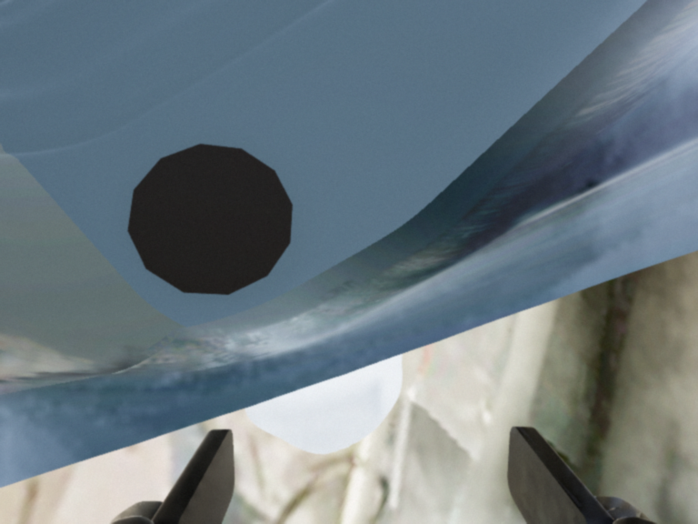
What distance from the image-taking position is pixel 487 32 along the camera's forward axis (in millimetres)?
203

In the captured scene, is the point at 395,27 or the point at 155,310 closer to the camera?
the point at 155,310

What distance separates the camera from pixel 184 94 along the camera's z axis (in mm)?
167

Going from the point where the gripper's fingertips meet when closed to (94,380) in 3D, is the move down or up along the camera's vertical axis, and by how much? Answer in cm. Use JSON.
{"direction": "up", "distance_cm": 3.7}

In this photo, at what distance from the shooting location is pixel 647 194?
0.035 m

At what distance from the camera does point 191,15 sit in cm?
17.2

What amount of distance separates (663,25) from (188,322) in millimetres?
242

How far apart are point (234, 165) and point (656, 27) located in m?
0.205

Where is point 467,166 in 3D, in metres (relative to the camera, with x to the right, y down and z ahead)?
(0.052, -0.042, 0.168)

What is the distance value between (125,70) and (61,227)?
0.077 meters

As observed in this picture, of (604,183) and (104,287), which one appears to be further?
(104,287)

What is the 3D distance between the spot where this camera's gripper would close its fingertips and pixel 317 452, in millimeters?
74

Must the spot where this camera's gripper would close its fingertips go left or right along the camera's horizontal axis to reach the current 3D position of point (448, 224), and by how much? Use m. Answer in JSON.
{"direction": "right", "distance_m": 0.030}

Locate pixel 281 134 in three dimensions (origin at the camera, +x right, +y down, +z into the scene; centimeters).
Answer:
(-3.0, -5.6, 17.1)

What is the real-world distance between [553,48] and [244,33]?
158 millimetres

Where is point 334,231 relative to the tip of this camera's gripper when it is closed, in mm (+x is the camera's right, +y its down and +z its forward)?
(-13, -70, 32)

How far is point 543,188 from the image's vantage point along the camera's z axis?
0.119 m

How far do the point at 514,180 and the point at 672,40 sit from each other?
0.093 metres

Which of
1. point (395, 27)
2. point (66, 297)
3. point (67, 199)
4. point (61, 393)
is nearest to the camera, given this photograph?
point (61, 393)

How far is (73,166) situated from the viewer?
14.4cm

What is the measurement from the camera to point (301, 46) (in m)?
0.181

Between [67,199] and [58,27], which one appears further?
[58,27]

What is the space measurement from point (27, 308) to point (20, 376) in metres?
0.045

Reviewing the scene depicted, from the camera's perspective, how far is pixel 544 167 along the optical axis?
0.442 ft

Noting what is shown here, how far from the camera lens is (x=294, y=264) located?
0.503 ft

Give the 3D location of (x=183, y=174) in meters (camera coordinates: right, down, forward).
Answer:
(-0.063, -0.033, 0.146)

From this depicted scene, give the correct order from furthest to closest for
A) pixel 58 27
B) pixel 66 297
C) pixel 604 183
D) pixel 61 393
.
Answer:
1. pixel 58 27
2. pixel 66 297
3. pixel 604 183
4. pixel 61 393
